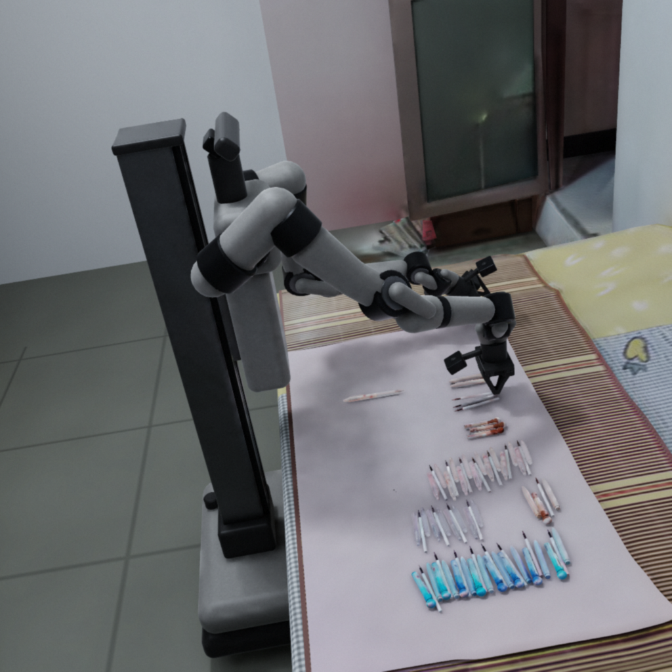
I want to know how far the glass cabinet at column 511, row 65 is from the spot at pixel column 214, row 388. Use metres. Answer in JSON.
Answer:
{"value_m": 2.14}
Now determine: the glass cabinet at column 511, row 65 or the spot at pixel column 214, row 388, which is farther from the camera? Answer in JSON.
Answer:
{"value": "glass cabinet at column 511, row 65"}
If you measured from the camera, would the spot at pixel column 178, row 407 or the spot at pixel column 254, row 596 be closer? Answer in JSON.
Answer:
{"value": "spot at pixel column 254, row 596"}
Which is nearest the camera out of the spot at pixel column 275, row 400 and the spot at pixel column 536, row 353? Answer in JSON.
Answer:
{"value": "spot at pixel column 536, row 353"}
